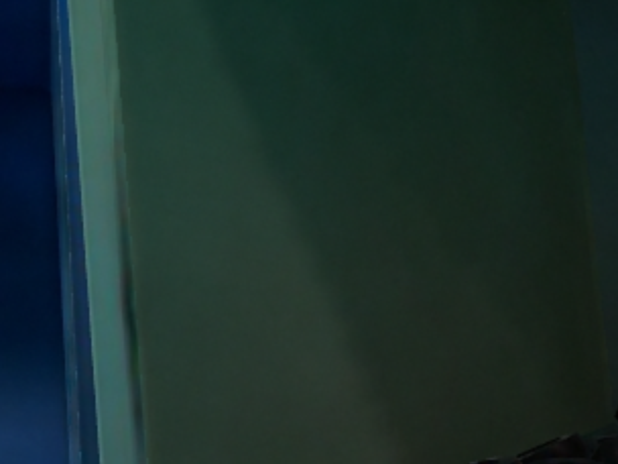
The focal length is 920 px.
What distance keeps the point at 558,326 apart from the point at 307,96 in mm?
243

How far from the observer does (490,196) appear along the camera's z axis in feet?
1.34

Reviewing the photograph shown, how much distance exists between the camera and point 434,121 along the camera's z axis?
364 millimetres

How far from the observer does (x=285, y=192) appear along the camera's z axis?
0.27 meters

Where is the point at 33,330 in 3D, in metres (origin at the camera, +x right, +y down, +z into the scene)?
(-0.167, 0.060, 0.573)

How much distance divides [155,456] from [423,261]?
0.16 m

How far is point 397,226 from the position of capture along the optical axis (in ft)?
1.06

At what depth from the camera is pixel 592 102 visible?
55.0cm

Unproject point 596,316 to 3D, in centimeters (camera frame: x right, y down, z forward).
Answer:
(17.1, 5.0, 53.6)

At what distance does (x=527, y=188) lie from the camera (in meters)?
0.46

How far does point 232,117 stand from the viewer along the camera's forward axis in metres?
0.25

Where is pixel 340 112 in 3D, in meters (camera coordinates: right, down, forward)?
(0.010, -0.038, 0.300)

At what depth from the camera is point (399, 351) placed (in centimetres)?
31.2

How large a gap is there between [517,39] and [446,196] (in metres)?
0.14

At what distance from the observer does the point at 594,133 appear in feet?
1.80
